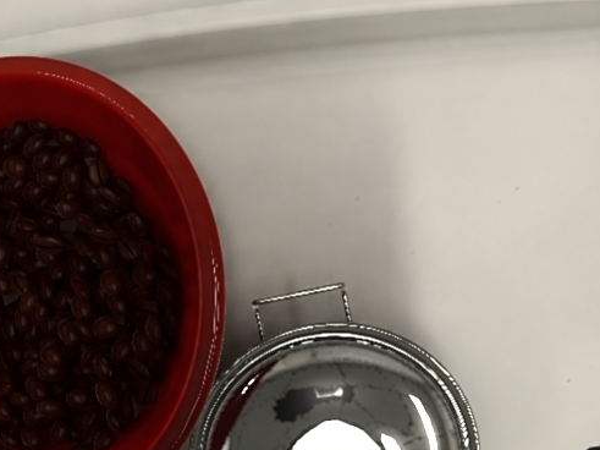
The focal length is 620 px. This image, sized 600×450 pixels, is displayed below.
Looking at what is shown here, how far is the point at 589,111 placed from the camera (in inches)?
9.82

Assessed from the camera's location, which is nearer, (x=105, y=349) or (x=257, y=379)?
(x=257, y=379)

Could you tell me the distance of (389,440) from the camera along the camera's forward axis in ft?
0.628

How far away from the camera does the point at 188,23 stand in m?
0.230

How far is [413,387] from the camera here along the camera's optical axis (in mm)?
197

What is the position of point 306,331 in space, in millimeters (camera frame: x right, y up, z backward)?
(2, -36, -206)

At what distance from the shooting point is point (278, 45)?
0.244m

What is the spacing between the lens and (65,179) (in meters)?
0.218

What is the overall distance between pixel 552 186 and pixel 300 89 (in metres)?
0.114

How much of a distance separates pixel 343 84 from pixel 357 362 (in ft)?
0.384

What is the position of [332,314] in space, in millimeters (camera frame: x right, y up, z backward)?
(13, -35, -242)

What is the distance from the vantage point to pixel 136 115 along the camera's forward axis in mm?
193

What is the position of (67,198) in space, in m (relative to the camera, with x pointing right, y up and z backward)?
(-0.088, 0.009, -0.224)

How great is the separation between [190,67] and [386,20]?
3.30 inches

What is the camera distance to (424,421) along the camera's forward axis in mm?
194

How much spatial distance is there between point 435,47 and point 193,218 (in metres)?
0.133

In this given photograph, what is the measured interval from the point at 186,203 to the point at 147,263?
1.67 inches

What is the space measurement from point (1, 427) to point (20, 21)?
0.594 feet

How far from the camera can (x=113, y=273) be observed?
22.6cm
